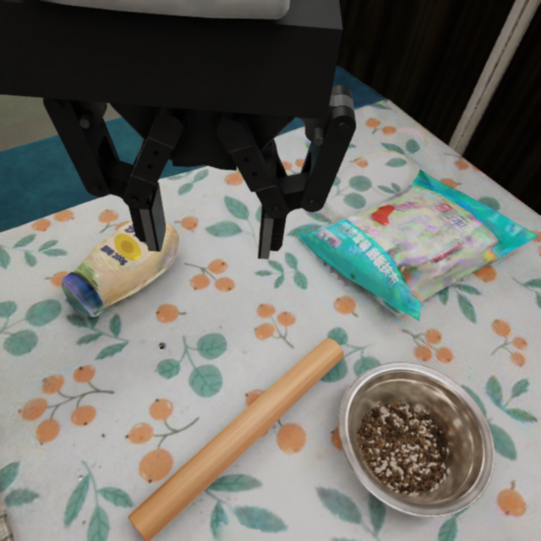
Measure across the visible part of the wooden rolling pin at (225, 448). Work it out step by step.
Real span ≈ 23.9 cm
Opposite edges: (137, 530), (339, 344)
Apparent span = sqrt((339 - 137)^2 + (530 - 344)^2) = 275 px
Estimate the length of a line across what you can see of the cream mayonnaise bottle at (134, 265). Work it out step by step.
Real span ≈ 6.9 cm
Opposite edges: (112, 234), (148, 283)
Apparent span = sqrt((148 - 112)^2 + (283 - 234)^2) = 61 px
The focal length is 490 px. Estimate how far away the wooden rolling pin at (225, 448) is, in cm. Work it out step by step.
Depth = focal length * real span / apparent span = 490 * 23.9 / 275 = 42.6 cm
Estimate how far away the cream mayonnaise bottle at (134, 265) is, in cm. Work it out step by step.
Depth = focal length * real span / apparent span = 490 * 6.9 / 61 = 55.4 cm
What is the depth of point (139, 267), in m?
0.515
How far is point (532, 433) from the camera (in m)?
0.472
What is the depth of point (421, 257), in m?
0.533
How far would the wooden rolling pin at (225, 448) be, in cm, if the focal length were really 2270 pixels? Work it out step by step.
Depth = focal length * real span / apparent span = 2270 * 23.9 / 275 = 197.3 cm
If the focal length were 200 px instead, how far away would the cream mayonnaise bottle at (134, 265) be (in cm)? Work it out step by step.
Depth = focal length * real span / apparent span = 200 * 6.9 / 61 = 22.6 cm
